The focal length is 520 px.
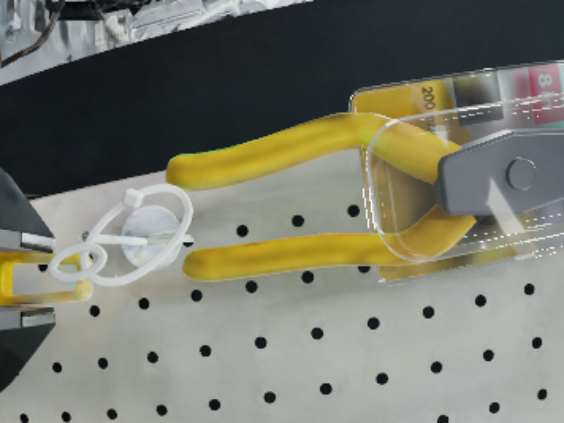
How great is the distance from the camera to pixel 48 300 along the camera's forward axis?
0.460ft

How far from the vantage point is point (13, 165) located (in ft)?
1.09

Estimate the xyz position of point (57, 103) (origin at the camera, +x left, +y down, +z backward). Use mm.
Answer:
(155, -76, -333)

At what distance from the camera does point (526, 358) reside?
248 millimetres

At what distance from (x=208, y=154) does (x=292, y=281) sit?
0.338ft

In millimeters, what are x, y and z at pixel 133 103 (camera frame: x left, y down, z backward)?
(98, -72, -329)

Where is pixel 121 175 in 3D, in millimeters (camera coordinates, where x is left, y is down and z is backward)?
(104, -24, -326)

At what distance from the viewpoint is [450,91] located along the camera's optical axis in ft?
0.58

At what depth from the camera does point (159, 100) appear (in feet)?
1.08

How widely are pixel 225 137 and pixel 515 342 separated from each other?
8.29 inches

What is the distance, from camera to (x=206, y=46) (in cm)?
33.0

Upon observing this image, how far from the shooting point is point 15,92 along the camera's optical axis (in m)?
0.34

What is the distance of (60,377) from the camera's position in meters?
0.26

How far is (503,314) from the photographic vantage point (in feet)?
0.83

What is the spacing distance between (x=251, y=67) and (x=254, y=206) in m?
0.11

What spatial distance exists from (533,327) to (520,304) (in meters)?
0.01

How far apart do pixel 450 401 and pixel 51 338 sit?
0.719 ft
